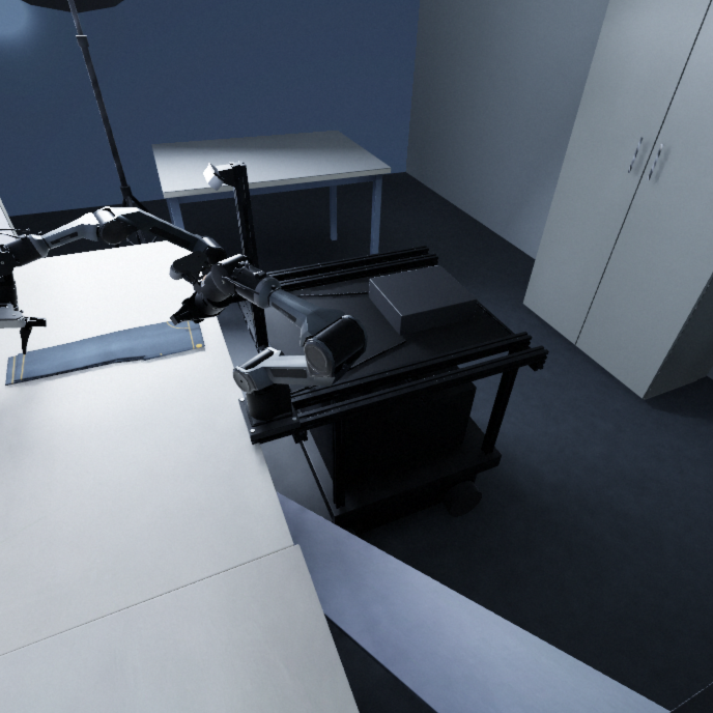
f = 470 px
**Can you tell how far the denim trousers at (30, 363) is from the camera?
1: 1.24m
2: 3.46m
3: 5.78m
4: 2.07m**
1

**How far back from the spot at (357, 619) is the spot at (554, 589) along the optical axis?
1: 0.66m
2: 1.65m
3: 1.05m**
1

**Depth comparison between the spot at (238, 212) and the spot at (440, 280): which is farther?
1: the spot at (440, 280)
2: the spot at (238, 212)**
1

